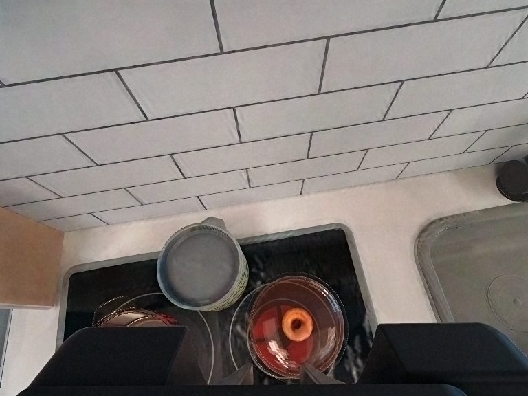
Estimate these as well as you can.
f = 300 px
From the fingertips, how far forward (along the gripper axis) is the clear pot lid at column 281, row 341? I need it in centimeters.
Approx. 7.5 cm.
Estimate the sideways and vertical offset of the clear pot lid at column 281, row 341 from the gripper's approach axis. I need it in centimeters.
0.7 cm to the right and 6.0 cm down.
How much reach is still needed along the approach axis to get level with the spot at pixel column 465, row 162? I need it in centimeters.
Approx. 18.6 cm.
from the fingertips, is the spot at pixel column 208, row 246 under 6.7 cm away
No.
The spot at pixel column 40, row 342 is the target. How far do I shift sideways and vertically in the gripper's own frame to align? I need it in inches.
8.1 in to the left and 3.3 in down.
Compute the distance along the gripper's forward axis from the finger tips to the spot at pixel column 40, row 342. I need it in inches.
Approx. 3.7 in.
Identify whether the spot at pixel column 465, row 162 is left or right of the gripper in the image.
Right.
